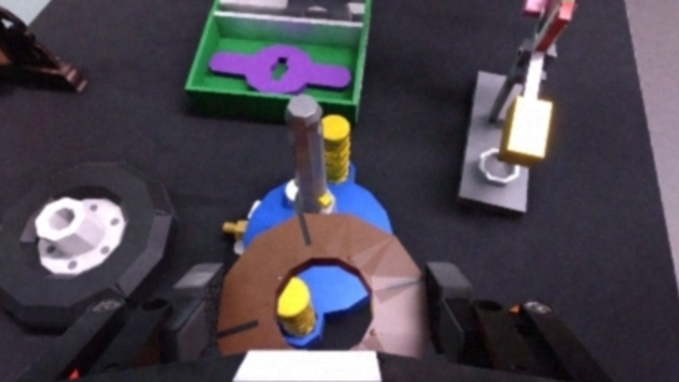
Q1. Depth to the brown ring disc seen at (411, 331), please.
A1. Around 107 millimetres.

Q2. Depth to the purple plate seen at (303, 70), please.
A2. Around 347 millimetres.

Q3. Depth to the grey stand seen at (508, 158), please.
A3. Around 253 millimetres.

Q4. Depth to pixel (625, 58), please.
A4. Around 387 millimetres.

Q5. Depth to pixel (552, 148), please.
A5. Around 333 millimetres.

